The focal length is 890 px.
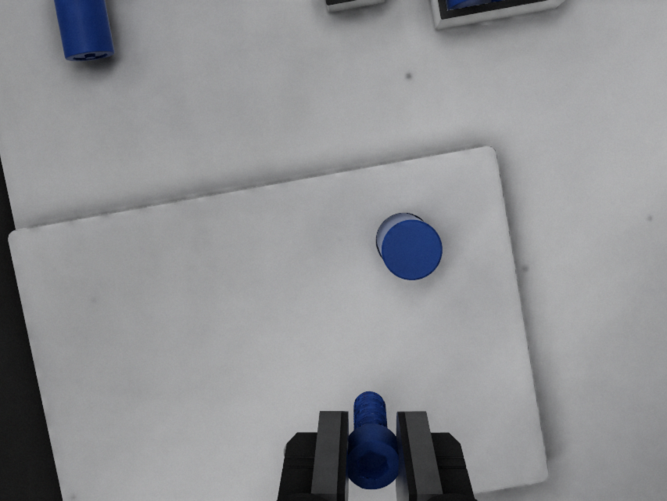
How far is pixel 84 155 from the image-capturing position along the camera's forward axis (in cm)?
28.5

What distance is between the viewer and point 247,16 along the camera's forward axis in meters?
0.280

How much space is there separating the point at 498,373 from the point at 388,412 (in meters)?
0.036

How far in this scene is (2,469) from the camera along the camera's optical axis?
30.1cm

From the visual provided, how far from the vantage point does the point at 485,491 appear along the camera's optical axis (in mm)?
291

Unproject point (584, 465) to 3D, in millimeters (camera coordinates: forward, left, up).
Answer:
(289, -82, -70)

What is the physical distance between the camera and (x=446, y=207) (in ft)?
0.885

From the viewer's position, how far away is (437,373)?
10.79 inches

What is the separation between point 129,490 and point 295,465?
0.109m

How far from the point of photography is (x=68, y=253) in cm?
27.4

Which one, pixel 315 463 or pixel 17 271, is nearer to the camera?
pixel 315 463

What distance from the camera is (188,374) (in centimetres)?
27.6

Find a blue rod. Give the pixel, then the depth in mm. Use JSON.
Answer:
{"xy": [91, 38], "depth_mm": 268}

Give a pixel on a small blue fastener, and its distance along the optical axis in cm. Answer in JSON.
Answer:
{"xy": [380, 448], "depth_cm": 20.2}

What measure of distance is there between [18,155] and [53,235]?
3.2cm

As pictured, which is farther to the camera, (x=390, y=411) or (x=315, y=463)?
(x=390, y=411)

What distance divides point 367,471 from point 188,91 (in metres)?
0.137

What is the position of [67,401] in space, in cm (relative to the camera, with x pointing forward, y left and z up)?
(27.7, 8.2, -4.6)
